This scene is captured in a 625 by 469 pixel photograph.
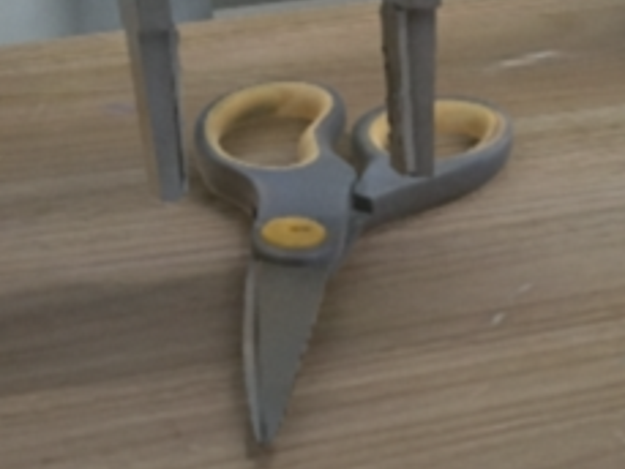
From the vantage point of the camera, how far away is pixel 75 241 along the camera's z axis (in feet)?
2.197

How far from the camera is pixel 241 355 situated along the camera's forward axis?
611 millimetres

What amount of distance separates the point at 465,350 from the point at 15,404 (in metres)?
0.105

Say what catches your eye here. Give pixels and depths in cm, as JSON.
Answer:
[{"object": "grey scissors", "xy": [331, 200], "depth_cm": 66.5}]

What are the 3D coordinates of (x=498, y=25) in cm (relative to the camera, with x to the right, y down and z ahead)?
(5.7, -6.4, 81.4)

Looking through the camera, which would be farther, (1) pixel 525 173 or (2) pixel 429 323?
(1) pixel 525 173

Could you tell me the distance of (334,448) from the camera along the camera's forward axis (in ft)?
1.874

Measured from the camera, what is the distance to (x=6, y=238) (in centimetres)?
67.1

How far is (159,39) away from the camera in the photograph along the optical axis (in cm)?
59.8

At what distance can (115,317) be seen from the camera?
2.066 feet

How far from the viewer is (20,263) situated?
25.89 inches

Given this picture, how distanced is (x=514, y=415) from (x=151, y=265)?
0.377 ft

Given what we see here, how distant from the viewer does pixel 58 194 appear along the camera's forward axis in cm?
69.6

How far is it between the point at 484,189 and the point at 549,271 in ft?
0.172

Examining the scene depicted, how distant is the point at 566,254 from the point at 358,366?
0.080m

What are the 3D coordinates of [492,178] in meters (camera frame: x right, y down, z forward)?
(0.048, -0.015, 0.702)

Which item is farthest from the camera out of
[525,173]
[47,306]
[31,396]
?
[525,173]
